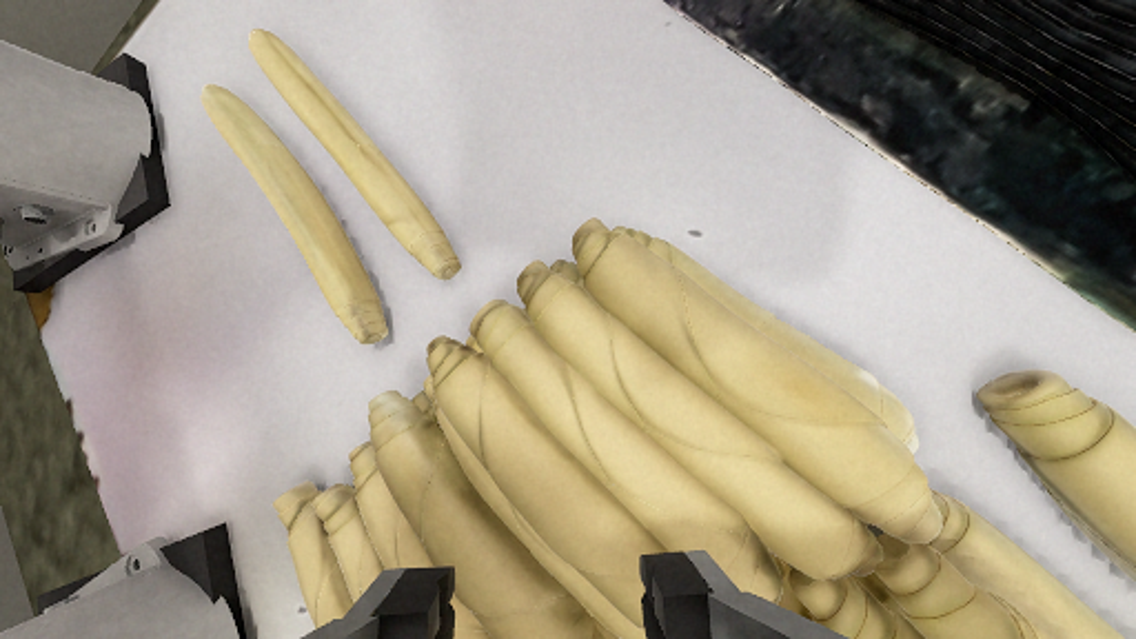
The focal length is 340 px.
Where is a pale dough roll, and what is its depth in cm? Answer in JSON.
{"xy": [804, 438], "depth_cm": 13.1}
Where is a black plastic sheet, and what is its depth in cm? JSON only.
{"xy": [984, 116], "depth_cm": 17.1}
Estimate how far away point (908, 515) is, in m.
0.126
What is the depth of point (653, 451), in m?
0.146
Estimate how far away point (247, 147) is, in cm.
26.0
